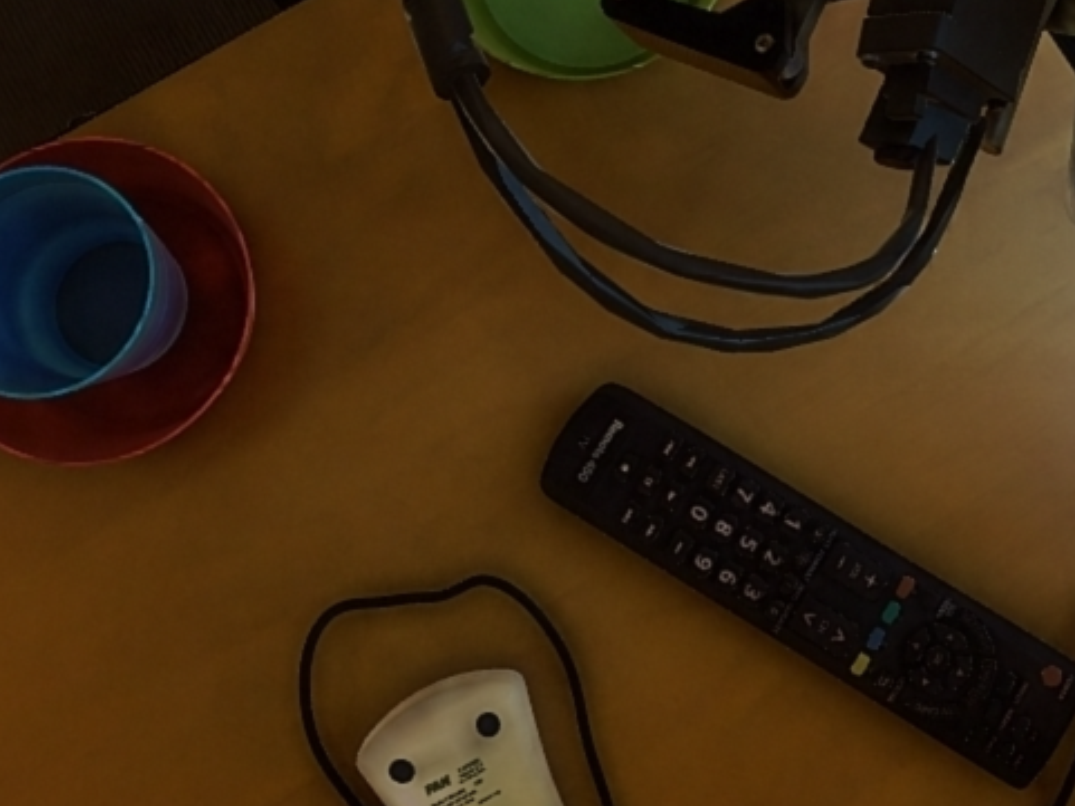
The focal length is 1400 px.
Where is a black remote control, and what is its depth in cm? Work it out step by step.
Location: (765, 541)
Endpoints: (565, 426), (1063, 736)
Size in the image = sqrt((1063 - 565)**2 + (736 - 426)**2) = 587 px
True size ~ 21.6 cm
Depth = focal length * true size / size in the image = 1400 * 21.6 / 587 = 51.5 cm
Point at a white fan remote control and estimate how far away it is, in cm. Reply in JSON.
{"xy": [474, 746], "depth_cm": 49.1}
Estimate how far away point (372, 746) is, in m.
0.488
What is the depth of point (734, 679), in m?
0.535
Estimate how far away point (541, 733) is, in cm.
53.0
